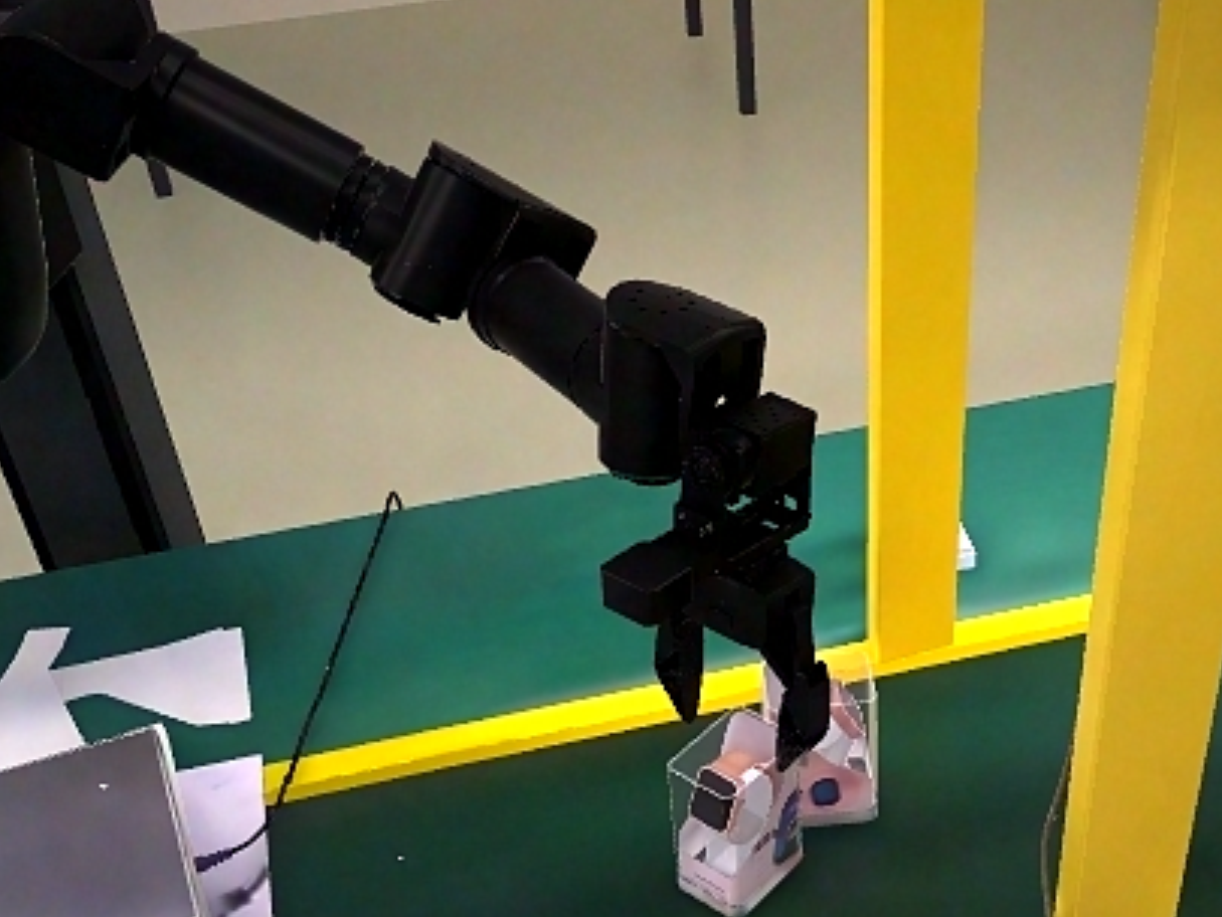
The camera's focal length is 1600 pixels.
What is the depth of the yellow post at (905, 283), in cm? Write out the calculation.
Physical span ≈ 8.0 cm
Endpoints: (869, 283), (971, 283)
Span in the image = 971 − 869 = 102 px
Distance = focal length × physical span ÷ span in the image = 1600 × 8.0 ÷ 102 = 125.5 cm
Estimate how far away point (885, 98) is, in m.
1.125
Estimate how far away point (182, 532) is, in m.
1.734
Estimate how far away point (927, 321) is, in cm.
124.6
